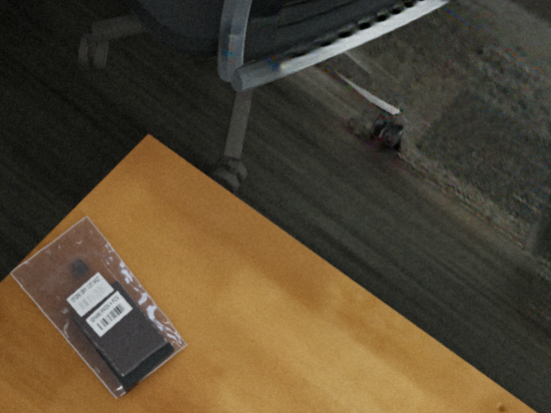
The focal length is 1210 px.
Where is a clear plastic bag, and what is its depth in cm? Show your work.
Position in the image: (93, 313)
Opposite edges: (64, 336), (136, 278)
Size in the image = √((136 − 64)² + (336 − 278)²) = 92 px
Actual size ≈ 11.5 cm
Distance = focal length × actual size ÷ size in the image = 1210 × 11.5 ÷ 92 = 151.2 cm
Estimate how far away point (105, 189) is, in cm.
150.3
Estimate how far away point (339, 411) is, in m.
1.411
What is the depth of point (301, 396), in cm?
141.4
